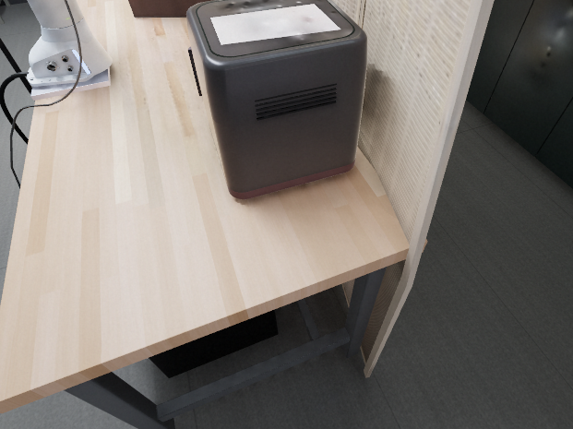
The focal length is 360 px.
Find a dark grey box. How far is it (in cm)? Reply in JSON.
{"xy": [298, 137], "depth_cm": 69.7}
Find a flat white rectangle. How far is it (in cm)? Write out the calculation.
Pixel: (246, 29)
Edge pixels: (216, 31), (327, 16)
Apparent size = sqrt((327 - 216)**2 + (31 - 16)**2) = 112 px
Real size ~ 20.0 cm
Distance = focal length * real size / apparent size = 360 * 20.0 / 112 = 64.3 cm
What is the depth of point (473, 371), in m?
1.269
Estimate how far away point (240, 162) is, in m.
0.692
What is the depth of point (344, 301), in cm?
144.3
